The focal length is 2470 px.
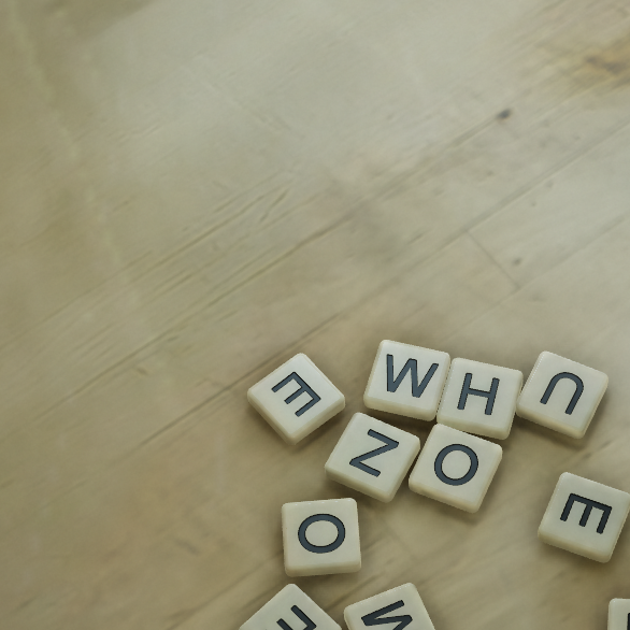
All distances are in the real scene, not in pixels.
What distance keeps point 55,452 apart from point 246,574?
0.202 ft

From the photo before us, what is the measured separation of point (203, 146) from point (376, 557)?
0.134 metres

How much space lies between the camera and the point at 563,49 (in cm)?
69.3

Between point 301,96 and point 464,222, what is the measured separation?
2.44 inches

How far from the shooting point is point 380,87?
2.262 ft

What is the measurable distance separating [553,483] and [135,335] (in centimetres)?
11.7

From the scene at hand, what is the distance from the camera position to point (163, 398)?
64.3 centimetres

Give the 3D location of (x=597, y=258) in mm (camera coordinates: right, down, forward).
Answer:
(75, -15, 657)

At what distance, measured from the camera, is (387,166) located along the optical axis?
676 millimetres

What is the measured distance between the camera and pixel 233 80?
694 mm

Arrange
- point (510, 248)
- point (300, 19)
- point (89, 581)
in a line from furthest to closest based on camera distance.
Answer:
point (300, 19)
point (510, 248)
point (89, 581)

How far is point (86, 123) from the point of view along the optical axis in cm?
68.9

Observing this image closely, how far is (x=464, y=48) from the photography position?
0.695 m

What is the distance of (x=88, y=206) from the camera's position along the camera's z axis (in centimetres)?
67.4

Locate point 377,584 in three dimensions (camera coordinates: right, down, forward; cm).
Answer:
(1.6, 6.7, 61.2)

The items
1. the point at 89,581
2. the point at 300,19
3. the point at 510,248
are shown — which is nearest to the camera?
the point at 89,581

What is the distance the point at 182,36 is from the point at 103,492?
0.477 feet

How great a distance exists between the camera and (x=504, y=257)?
0.659 m

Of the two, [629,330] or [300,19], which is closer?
[629,330]

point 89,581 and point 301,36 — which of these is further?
point 301,36

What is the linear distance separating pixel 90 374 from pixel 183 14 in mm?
119

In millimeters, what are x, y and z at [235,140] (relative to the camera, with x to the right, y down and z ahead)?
(-22, -48, 683)
